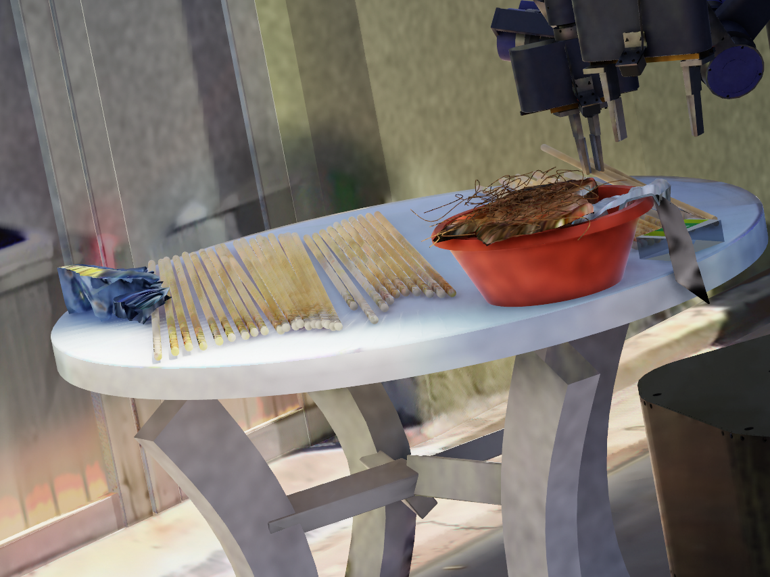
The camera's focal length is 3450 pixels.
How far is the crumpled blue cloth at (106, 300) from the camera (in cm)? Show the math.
Physical span ≈ 6.6 cm
Edge pixels: (106, 320), (108, 267)
Span in pixels = sqrt((108 - 106)^2 + (320 - 267)^2) = 53 px
Distance from the camera = focal length * physical span / span in pixels = 3450 * 6.6 / 53 = 429.6 cm
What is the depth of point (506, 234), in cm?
385.6
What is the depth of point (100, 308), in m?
4.297
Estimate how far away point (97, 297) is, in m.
4.293
